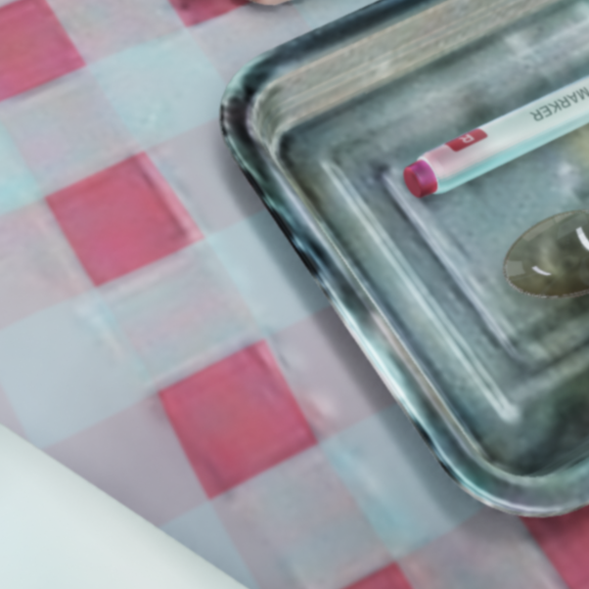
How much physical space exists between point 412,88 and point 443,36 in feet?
0.07

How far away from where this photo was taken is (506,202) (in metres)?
0.47

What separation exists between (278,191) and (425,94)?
8.3 centimetres

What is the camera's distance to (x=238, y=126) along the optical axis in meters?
0.45

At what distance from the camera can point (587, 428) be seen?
0.43 metres

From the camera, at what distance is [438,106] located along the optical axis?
484 millimetres

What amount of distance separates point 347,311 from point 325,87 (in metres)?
0.10

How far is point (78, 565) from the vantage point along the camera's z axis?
13.70 inches

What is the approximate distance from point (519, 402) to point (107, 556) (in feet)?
0.49

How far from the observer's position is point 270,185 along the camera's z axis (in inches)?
17.22

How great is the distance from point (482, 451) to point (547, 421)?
24mm

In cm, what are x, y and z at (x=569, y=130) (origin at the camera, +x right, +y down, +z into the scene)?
(9.7, -5.8, 47.6)

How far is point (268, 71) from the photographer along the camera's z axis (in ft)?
1.50

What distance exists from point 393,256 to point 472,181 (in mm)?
42

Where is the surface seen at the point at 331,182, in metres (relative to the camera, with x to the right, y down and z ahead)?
(0.013, -0.039, 0.467)

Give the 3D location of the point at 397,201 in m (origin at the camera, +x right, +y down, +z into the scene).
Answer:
(0.035, -0.032, 0.465)

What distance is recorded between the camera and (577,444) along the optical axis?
430mm

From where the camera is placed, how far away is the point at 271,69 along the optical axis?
0.46 meters

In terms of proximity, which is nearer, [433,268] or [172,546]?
[172,546]
